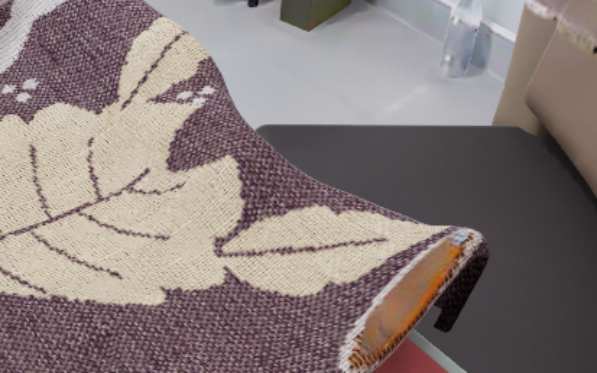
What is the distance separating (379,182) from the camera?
106.1 centimetres

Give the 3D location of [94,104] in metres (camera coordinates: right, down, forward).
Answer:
(-0.135, -0.055, 0.630)

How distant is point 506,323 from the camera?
920mm

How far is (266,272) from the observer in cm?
51.4

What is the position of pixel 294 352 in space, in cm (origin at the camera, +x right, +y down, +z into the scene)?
(-0.3, 7.9, 46.7)

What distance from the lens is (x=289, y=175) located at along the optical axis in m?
0.546

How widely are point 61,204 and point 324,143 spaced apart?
569 mm

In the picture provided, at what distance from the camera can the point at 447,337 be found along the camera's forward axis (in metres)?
0.897

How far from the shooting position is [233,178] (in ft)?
1.785

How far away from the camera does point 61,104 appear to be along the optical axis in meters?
0.636

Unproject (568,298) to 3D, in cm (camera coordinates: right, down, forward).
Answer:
(24.8, 10.6, 95.5)

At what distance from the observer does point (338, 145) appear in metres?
1.106

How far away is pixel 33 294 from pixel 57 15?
0.256 meters

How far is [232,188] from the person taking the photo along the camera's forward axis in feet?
1.779
